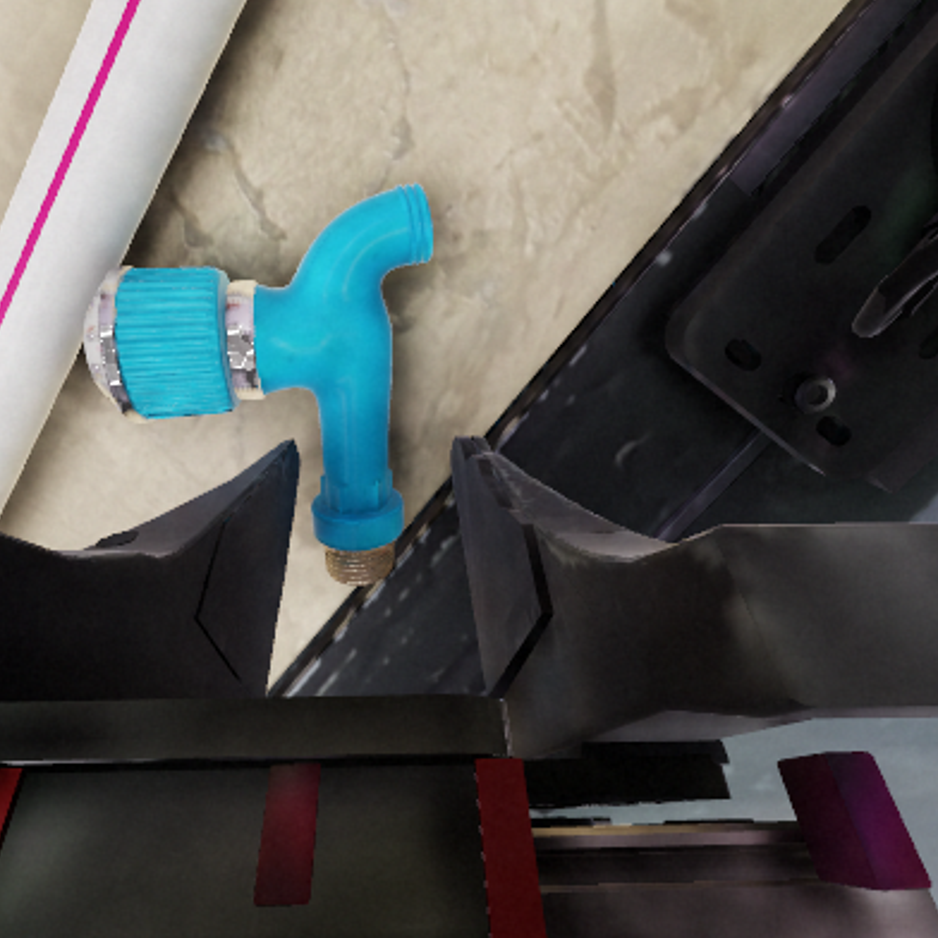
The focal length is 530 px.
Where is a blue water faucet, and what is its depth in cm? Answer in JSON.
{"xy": [305, 333], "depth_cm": 12.8}
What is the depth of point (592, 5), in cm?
13.5
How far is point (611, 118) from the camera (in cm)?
14.2
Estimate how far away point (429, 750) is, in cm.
3.0
